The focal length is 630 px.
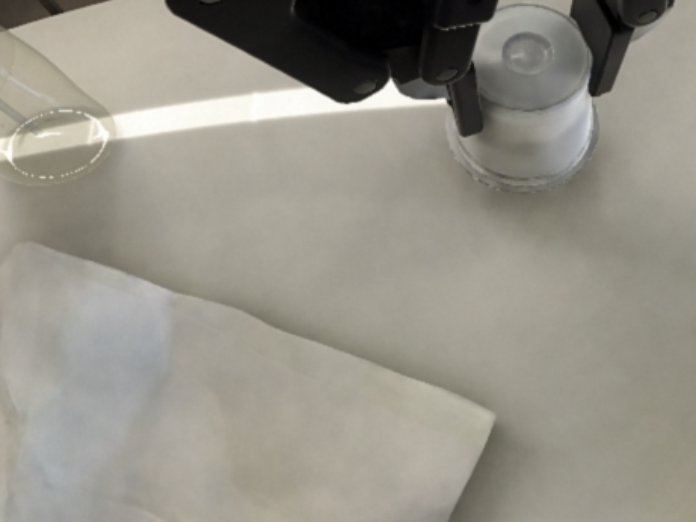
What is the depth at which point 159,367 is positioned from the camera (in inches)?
9.13

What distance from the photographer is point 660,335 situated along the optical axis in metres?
0.198

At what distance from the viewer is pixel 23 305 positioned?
0.752 feet

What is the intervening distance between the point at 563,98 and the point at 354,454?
0.126 metres

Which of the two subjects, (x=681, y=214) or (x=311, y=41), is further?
(x=681, y=214)

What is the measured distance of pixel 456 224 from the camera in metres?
0.225

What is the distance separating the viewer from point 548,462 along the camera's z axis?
19.7cm

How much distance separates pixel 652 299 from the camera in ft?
0.663

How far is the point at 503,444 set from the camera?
20.2 cm

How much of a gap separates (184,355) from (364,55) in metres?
0.146

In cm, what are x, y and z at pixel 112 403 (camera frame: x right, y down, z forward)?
(-9.0, 5.1, 22.2)

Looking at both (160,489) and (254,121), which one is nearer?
(160,489)

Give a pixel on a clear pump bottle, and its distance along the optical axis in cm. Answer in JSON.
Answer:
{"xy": [9, 86], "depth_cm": 21.2}

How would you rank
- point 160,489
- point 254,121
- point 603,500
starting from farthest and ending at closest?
point 254,121 → point 160,489 → point 603,500

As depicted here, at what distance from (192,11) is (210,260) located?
0.155 meters

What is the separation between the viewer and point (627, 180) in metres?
0.215

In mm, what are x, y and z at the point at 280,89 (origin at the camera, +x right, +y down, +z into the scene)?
(-30, -71, 256)

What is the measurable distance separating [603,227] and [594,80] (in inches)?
2.70
